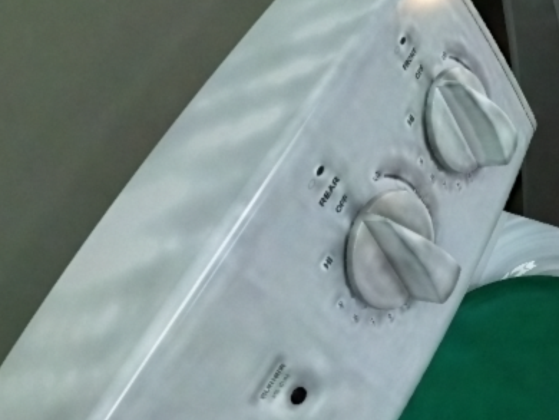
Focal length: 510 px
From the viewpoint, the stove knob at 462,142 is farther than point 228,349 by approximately 53 millimetres.
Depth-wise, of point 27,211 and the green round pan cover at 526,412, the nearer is point 27,211.
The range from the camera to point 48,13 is 207 millimetres.
